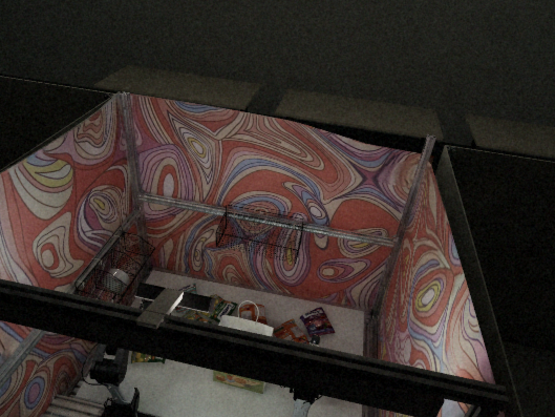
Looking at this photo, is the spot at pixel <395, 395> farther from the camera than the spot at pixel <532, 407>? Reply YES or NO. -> NO
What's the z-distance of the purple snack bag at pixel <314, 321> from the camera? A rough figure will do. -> 2.0 m or so.
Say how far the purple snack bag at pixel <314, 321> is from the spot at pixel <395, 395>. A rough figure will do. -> They're about 1.2 m apart.
